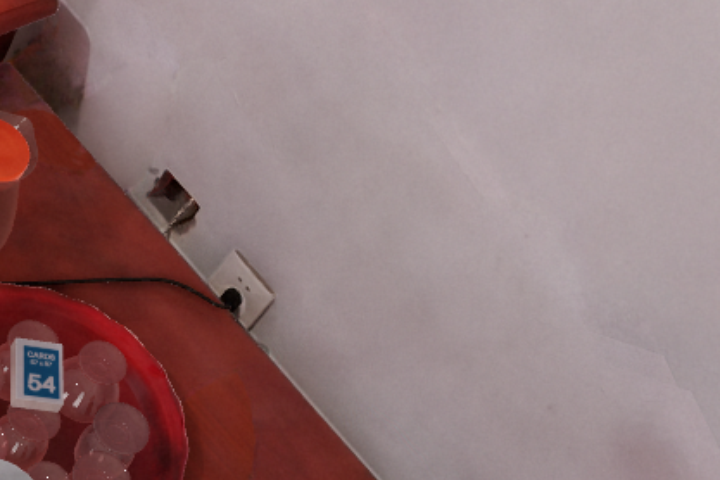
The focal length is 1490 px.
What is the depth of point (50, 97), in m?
2.10
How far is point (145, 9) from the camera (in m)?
1.92
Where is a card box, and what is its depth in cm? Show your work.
Position in the image: (42, 365)
Endpoints: (10, 375), (62, 375)
Size in the image = 62 − 10 = 52 px
Real size ≈ 5.6 cm
Depth = focal length × real size ÷ size in the image = 1490 × 5.6 ÷ 52 = 160.5 cm
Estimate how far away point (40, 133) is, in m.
1.96
